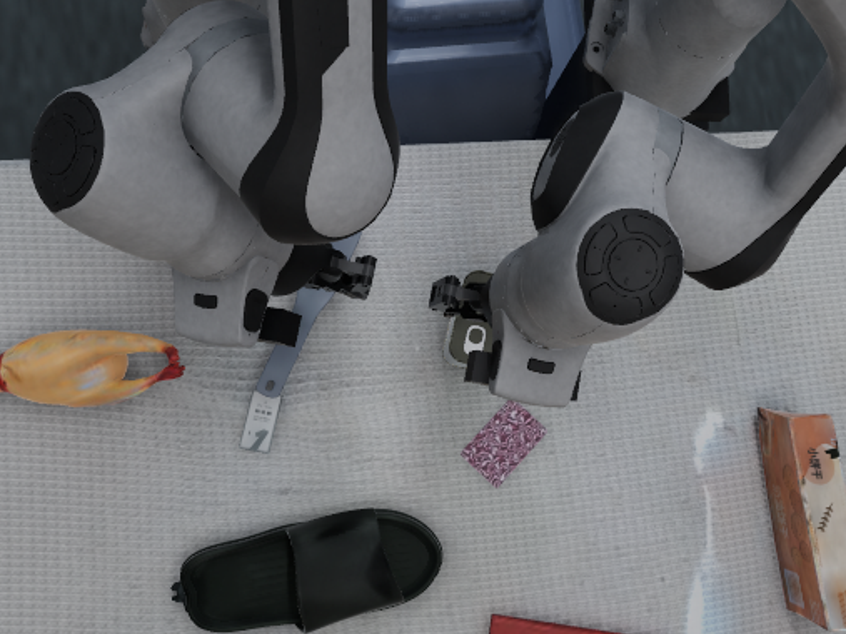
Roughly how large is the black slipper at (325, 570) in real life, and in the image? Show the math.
Physical size ≈ 26.6 cm
Endpoints: (185, 609), (438, 539)
Size in the image = √((438 - 185)² + (609 - 539)²) = 263 px
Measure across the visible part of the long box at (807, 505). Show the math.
Physical size ≈ 23.6 cm
Endpoints: (789, 412), (833, 630)
Size in the image = √((833 - 789)² + (630 - 412)²) = 222 px
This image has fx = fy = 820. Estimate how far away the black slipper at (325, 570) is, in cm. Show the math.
Depth = focal length · physical size / size in the image = 820 · 26.6 / 263 = 82.9 cm
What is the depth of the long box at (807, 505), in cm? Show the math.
Depth = focal length · physical size / size in the image = 820 · 23.6 / 222 = 87.2 cm
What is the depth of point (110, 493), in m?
0.861
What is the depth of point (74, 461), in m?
0.859
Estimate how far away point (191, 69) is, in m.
0.484
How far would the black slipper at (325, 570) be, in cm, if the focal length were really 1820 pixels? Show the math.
Depth = focal length · physical size / size in the image = 1820 · 26.6 / 263 = 184.1 cm
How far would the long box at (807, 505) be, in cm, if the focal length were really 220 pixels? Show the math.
Depth = focal length · physical size / size in the image = 220 · 23.6 / 222 = 23.4 cm
